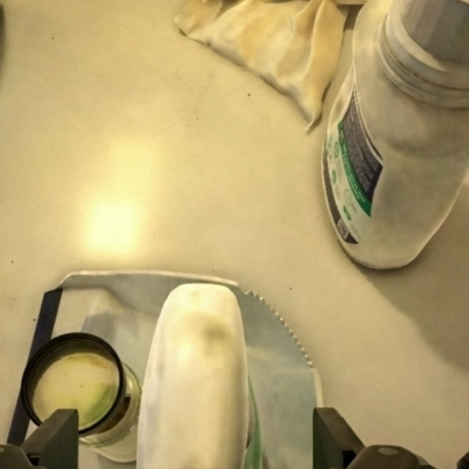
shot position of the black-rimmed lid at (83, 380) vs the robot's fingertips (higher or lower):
higher
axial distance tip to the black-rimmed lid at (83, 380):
13.0 cm
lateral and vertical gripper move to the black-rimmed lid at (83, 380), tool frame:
left by 6.0 cm, then down by 1.3 cm
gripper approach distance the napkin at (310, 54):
32.3 cm
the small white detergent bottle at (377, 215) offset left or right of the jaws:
right by 10.9 cm
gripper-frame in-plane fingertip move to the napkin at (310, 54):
right by 8.6 cm, then up by 21.6 cm
